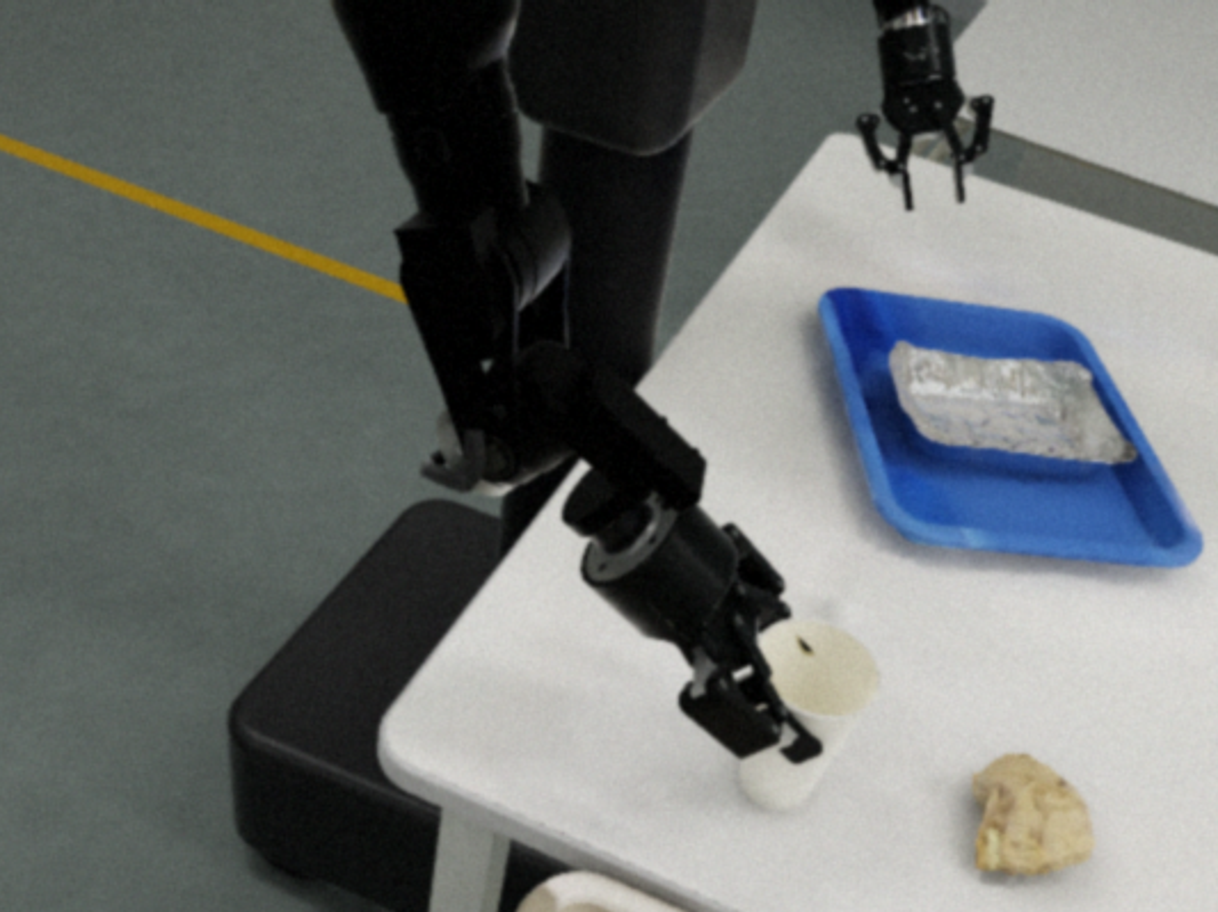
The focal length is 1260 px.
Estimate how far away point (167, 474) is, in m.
2.017
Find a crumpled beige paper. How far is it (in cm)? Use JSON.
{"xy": [1050, 833], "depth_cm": 77.6}
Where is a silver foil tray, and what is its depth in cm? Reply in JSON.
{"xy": [954, 396], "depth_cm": 121.7}
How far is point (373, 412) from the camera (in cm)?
224.0
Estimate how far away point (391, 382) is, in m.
2.318
